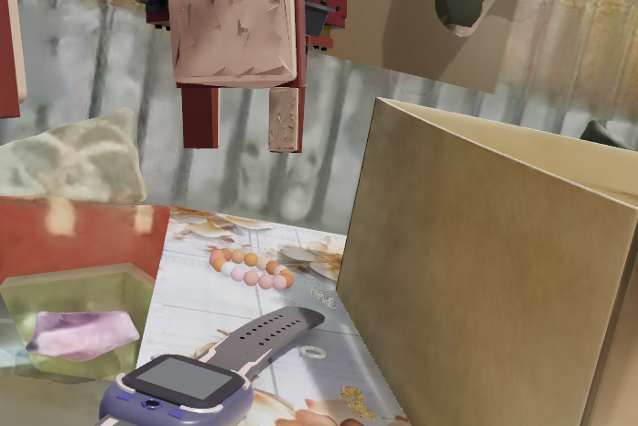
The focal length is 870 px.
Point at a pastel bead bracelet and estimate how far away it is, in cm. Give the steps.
Pixel: (286, 278)
Edges: (209, 256), (292, 282)
Size in the image = √((292 - 209)² + (282 - 256)²) = 87 px
Actual size ≈ 5.3 cm
Depth = focal length × actual size / size in the image = 870 × 5.3 / 87 = 53.0 cm
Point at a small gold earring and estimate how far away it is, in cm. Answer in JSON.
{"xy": [351, 391], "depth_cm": 37.2}
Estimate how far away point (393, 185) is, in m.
0.427
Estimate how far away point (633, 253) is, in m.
0.215
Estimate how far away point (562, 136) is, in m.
0.534
